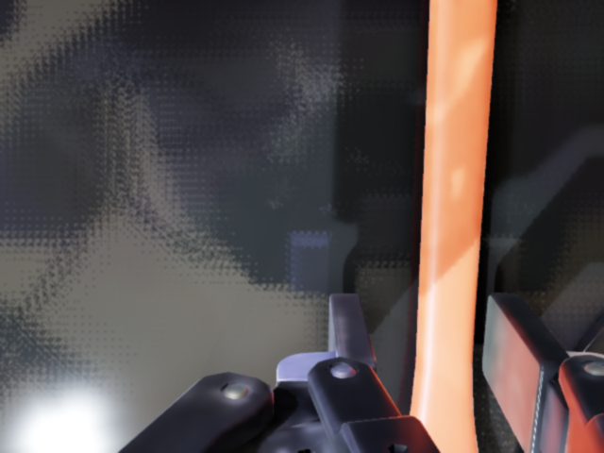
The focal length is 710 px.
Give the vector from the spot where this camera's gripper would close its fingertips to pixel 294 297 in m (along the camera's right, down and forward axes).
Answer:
(-0.031, -0.007, 0.005)

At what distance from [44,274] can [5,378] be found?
0.032 meters

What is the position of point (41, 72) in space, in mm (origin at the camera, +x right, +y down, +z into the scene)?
(-59, -35, 162)

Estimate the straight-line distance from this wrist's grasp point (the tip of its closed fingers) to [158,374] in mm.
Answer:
68

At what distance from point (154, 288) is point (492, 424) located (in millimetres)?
95

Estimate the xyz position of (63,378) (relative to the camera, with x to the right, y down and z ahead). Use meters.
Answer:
(-0.062, 0.040, 0.185)

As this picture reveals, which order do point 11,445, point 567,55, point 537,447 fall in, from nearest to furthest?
1. point 537,447
2. point 567,55
3. point 11,445

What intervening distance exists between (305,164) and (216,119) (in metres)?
0.023

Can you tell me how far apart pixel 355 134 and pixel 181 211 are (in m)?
0.045

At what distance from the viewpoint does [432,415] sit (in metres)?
0.172

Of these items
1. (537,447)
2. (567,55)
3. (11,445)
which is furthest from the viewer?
(11,445)

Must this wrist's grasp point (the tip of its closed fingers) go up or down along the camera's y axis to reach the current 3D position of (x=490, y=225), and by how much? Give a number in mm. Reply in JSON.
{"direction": "up", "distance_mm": 25}

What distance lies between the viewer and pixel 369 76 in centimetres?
16.1

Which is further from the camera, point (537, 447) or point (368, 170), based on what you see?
point (368, 170)

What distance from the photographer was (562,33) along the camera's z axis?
15.8 cm

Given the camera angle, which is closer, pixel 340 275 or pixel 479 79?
pixel 479 79

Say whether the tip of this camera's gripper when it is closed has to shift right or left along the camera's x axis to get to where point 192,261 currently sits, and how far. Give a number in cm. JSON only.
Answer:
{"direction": "left", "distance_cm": 5.6}

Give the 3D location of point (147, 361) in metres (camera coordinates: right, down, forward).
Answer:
(-0.040, 0.035, 0.184)

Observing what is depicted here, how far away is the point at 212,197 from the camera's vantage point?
0.170m

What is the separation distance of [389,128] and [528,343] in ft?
0.186

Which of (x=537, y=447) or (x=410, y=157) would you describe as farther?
(x=410, y=157)

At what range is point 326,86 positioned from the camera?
162 millimetres

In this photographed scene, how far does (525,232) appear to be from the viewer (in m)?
0.172

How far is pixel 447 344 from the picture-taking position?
167 mm

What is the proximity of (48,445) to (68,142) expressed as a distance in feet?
0.274

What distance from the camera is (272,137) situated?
0.543 feet

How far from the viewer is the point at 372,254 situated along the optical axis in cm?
17.4
